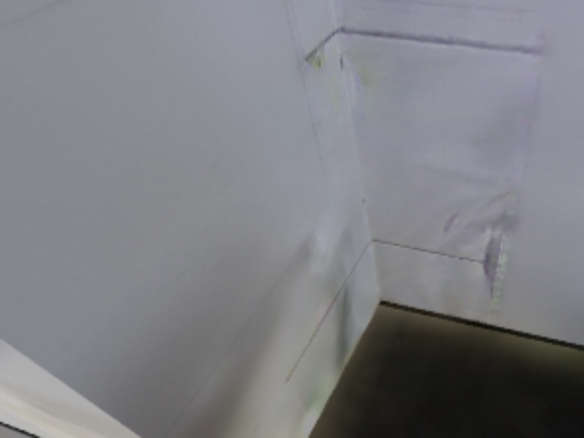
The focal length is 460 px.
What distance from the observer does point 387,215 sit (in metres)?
0.465

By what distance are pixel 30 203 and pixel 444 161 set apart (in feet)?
0.953

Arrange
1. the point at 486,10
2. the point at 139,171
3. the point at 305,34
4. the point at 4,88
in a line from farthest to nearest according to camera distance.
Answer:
the point at 305,34 → the point at 486,10 → the point at 139,171 → the point at 4,88

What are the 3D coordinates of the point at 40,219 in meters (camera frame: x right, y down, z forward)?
(-0.091, 0.000, 0.208)

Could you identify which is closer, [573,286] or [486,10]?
[486,10]

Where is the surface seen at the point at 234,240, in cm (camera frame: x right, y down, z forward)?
(-3.1, 1.3, 30.8)

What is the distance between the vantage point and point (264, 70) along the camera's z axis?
287mm

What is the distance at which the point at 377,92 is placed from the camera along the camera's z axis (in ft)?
1.189

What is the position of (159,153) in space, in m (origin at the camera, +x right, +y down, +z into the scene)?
(-0.058, -0.032, 0.243)

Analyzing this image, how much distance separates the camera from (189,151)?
25.8 cm

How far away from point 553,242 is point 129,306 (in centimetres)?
34.8

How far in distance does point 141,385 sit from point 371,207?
26.9cm

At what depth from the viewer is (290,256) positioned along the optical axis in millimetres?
369

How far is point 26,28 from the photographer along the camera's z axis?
18.5cm

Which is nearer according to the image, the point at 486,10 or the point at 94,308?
the point at 94,308

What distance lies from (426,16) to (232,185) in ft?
0.563

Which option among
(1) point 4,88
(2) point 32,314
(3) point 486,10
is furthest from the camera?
(3) point 486,10

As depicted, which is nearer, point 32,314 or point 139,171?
point 32,314

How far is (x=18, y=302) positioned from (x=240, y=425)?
218mm

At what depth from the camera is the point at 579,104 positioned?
28.3 centimetres

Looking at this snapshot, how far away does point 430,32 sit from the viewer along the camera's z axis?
30.5 centimetres

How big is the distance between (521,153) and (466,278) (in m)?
0.190

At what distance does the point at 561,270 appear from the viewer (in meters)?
0.405
